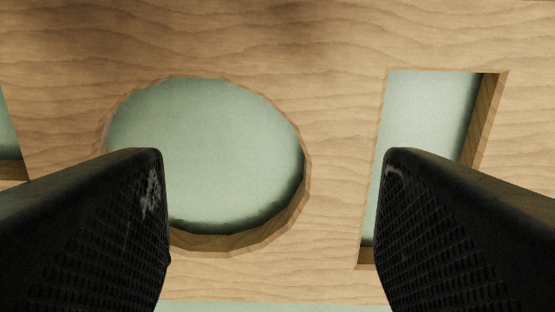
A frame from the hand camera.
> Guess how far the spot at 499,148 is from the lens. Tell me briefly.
The depth of the spot at 499,148 is 13.2 cm.
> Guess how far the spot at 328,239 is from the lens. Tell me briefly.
The depth of the spot at 328,239 is 15.0 cm.
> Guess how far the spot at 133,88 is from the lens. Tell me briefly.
The depth of the spot at 133,88 is 12.3 cm.
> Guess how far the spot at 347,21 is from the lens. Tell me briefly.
The depth of the spot at 347,21 is 11.3 cm.
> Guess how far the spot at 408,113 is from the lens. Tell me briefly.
The depth of the spot at 408,113 is 14.1 cm.
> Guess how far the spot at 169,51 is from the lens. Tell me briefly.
The depth of the spot at 169,51 is 11.7 cm.
